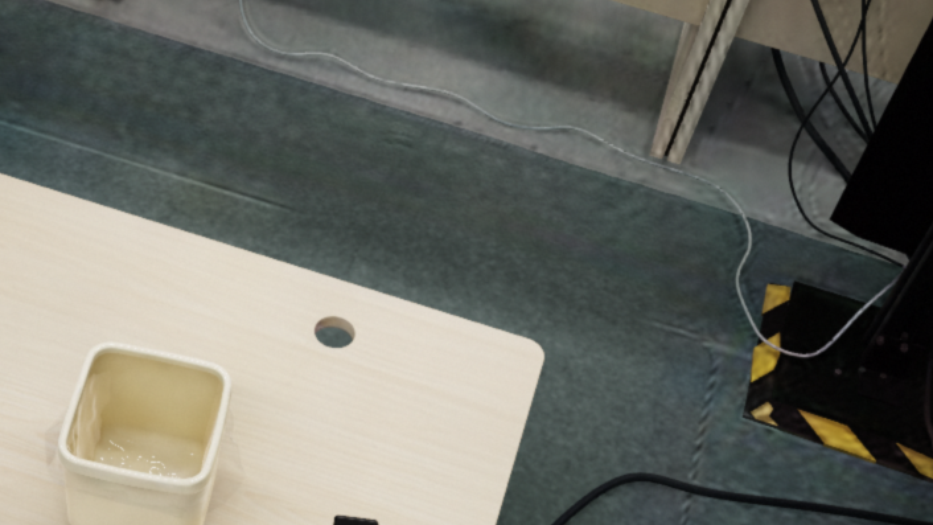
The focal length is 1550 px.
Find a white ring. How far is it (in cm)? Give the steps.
Position in the image: (64, 438)
Endpoints: (70, 401), (223, 435)
Span in the image = √((223 − 70)² + (435 − 401)²) = 157 px
Actual span ≈ 16.1 cm
Depth = focal length × actual span / span in the image = 1550 × 16.1 / 157 = 158.9 cm
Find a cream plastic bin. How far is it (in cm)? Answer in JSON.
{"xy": [114, 524], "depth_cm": 163.5}
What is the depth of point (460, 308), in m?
2.749
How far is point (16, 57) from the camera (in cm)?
302.5
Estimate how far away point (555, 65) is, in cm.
319.4
